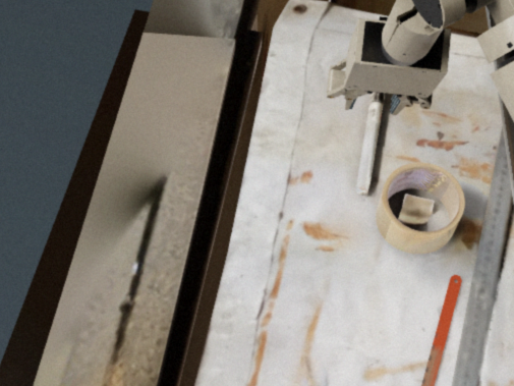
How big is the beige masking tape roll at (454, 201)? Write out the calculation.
Real size: about 9.8 cm
Opposite edges: (405, 252), (434, 165)
Apparent size = sqrt((434 - 405)^2 + (252 - 165)^2) = 92 px
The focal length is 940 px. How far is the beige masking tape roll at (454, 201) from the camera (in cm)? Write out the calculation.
Depth = focal length * real size / apparent size = 940 * 9.8 / 92 = 100.1 cm
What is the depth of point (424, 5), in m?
0.690
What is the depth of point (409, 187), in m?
1.044
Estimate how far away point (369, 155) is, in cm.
104.5
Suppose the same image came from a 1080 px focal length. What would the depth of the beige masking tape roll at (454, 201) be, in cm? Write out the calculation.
Depth = focal length * real size / apparent size = 1080 * 9.8 / 92 = 115.0 cm
